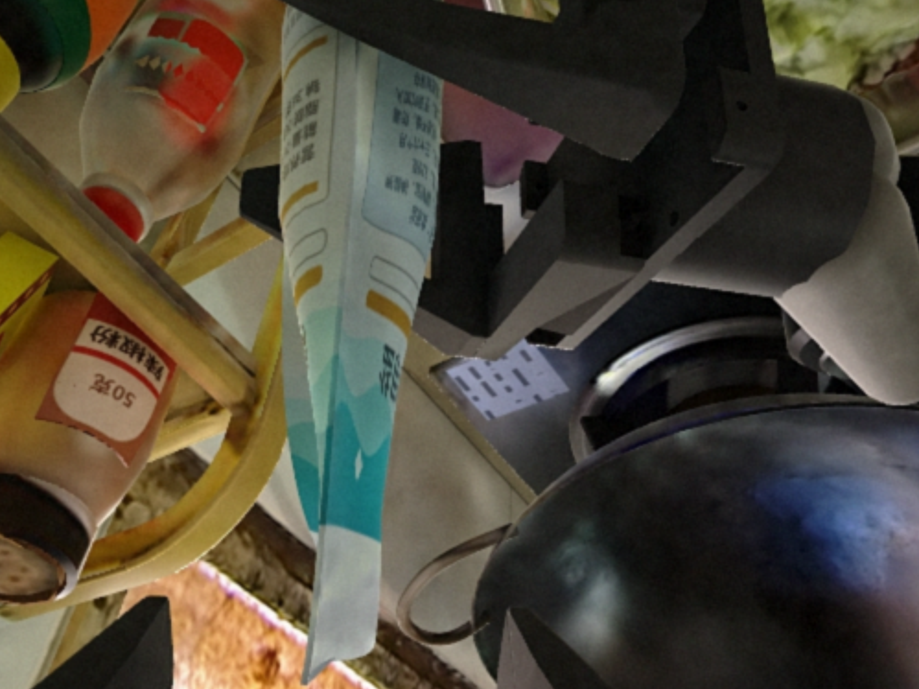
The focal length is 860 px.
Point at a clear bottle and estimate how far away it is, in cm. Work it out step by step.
Location: (209, 43)
Opposite edges: (117, 42), (248, 136)
Span in the image = sqrt((248 - 117)^2 + (136 - 42)^2) = 161 px
Actual span ≈ 7.8 cm
Depth = focal length * actual span / span in the image = 860 * 7.8 / 161 = 41.7 cm
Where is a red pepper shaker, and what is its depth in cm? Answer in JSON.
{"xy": [78, 373], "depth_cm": 28.0}
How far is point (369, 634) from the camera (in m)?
0.172
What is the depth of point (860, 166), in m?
0.205
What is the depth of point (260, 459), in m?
0.303
